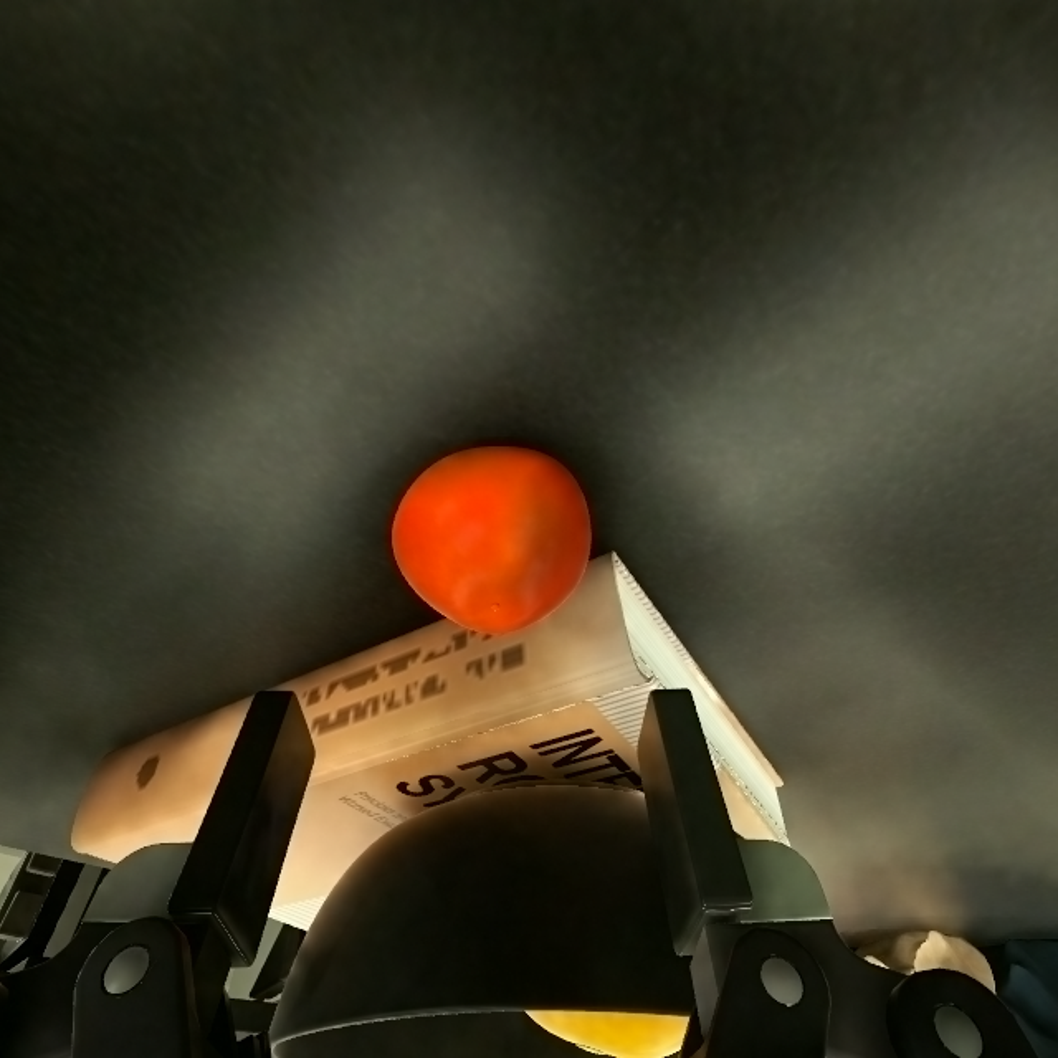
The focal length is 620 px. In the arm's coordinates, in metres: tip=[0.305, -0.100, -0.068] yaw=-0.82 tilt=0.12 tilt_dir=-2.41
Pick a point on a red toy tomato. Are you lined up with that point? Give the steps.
Red toy tomato: pixel (471, 566)
Spot straight below the gripper: (484, 605)
Gap right in the image ~ -0.002 m
Gap up in the image ~ 0.011 m
Image right, in the arm's axes = (cos(yaw), sin(yaw)) = (cos(-0.82), sin(-0.82)) = (0.682, -0.731)
Image up, in the arm's axes = (-sin(yaw), cos(yaw)) = (0.731, 0.682)
Move = gap right * image right + gap up * image up = -0.002 * (0.682, -0.731) + 0.011 * (0.731, 0.682) = (0.007, 0.009) m
Goal = tip + move = (0.305, -0.100) + (0.007, 0.009) = (0.312, -0.091) m
Length of the move = sqrt(0.007**2 + 0.009**2) = 0.011 m
Lined up (within 0.02 m)? 0.011 < 0.02, so yes
